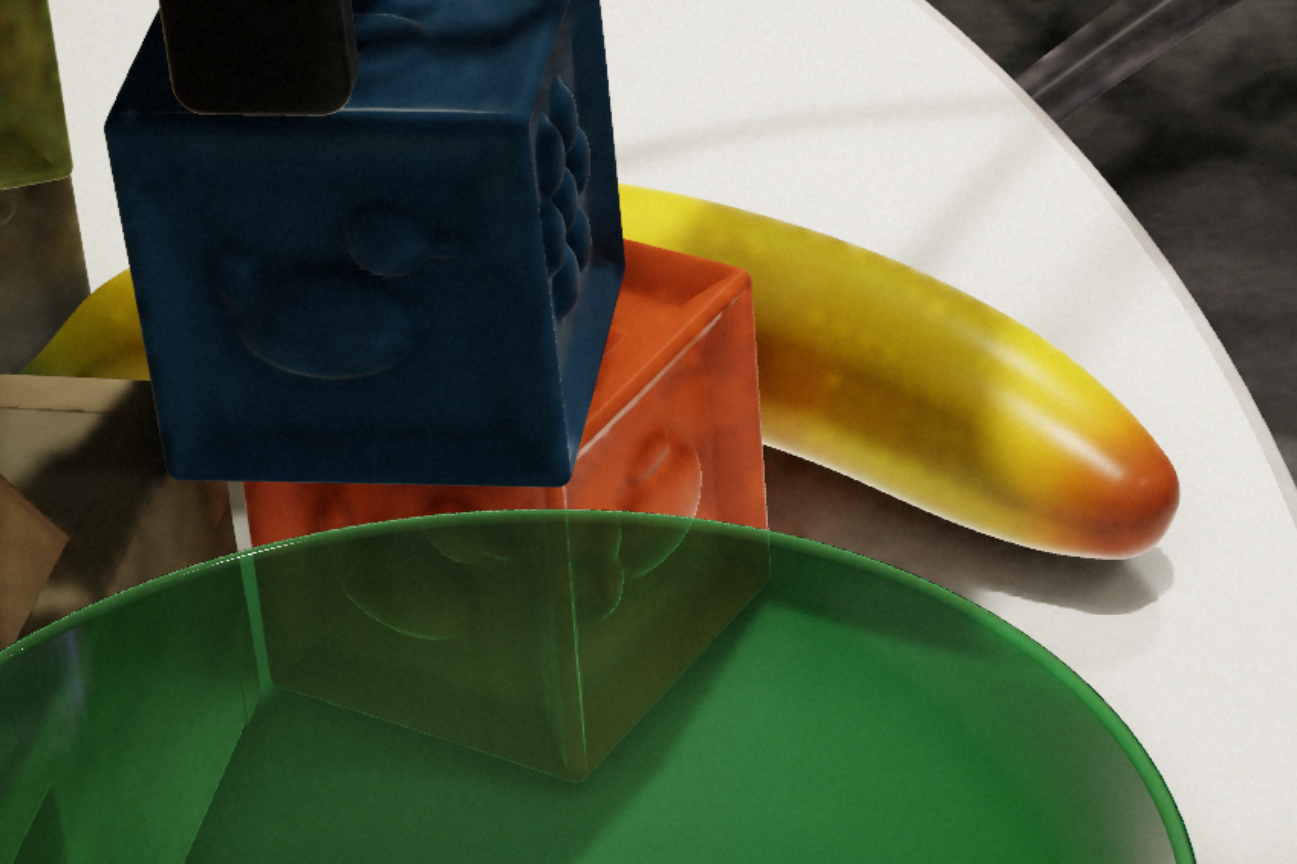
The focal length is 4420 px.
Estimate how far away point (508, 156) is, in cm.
54.7
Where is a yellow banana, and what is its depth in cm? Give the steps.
Location: (953, 376)
Opposite edges: (845, 475), (928, 274)
Span in pixels = √((928 − 845)² + (475 − 274)²) = 217 px
Physical span ≈ 3.2 cm
Depth = focal length × physical span ÷ span in pixels = 4420 × 3.2 ÷ 217 = 65.2 cm
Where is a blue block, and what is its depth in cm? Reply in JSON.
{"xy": [263, 309], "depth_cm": 56.4}
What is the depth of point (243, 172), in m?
0.556
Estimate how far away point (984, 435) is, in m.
0.631
